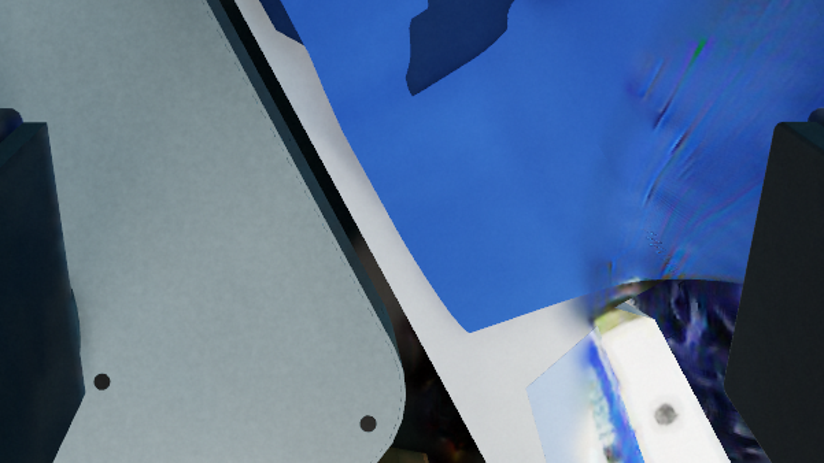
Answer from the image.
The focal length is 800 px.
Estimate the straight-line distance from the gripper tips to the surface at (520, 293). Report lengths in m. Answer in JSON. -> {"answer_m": 0.148}
